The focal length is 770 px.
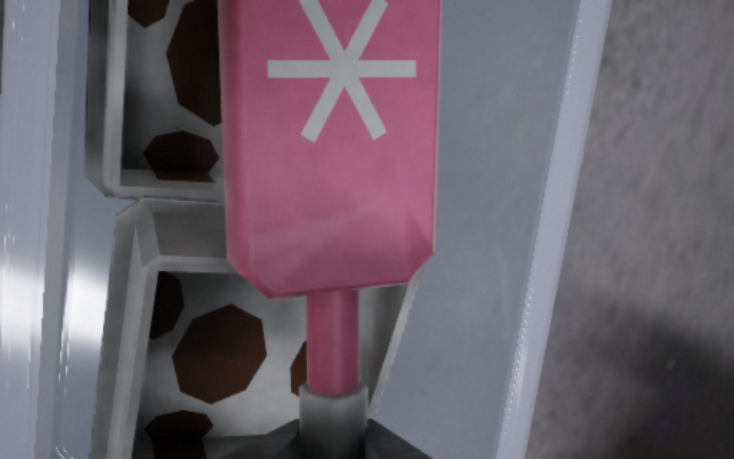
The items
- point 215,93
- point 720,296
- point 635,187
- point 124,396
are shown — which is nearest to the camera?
point 124,396

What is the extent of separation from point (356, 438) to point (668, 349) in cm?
15.8

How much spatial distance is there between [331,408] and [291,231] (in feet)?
0.121

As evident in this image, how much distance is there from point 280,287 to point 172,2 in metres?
0.077

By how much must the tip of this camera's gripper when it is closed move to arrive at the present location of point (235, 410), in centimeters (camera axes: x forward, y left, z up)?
(3.6, 2.7, -0.4)

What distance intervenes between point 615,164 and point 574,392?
7.7 cm

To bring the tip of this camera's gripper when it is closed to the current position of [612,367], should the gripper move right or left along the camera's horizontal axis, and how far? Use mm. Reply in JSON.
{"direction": "right", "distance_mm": 91}

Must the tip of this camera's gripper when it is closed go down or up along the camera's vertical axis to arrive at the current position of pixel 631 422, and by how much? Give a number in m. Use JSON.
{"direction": "down", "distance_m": 0.024}

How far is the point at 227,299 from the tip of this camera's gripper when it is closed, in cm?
4.1

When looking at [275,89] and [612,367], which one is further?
[612,367]

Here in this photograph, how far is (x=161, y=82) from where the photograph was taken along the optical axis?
0.588 ft

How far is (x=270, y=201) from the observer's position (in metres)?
0.137

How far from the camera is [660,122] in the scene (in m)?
0.245

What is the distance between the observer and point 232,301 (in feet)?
0.609

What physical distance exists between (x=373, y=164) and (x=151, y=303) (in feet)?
0.170

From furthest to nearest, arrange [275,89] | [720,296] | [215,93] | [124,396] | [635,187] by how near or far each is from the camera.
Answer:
[720,296] > [635,187] > [215,93] > [124,396] > [275,89]

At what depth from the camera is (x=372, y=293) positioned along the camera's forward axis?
7.40 inches

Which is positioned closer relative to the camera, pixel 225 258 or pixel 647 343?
pixel 225 258

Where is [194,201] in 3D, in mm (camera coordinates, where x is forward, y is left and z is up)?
(163, 37, 6)

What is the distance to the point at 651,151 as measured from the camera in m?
0.246

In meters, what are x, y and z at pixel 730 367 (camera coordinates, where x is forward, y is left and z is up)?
(0.283, -0.134, -0.051)

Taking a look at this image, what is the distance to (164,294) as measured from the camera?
0.178 meters

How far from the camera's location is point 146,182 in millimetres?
166

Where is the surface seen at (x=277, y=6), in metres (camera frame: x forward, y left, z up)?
(0.130, 0.015, 0.038)

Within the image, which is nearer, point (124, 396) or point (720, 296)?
point (124, 396)

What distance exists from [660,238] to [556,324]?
0.152 feet

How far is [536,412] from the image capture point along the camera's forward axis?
0.254 m
